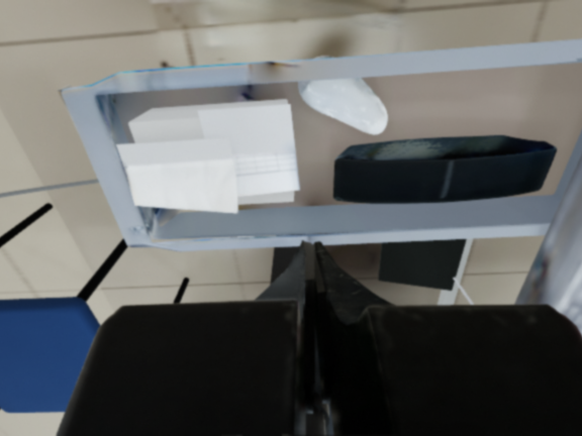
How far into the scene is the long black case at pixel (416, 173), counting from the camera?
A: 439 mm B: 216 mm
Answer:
B: 216 mm
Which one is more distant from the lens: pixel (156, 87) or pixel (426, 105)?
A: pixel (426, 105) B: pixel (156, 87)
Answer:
A: pixel (426, 105)
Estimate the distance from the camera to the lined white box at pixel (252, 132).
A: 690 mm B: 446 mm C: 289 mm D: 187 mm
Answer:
D: 187 mm
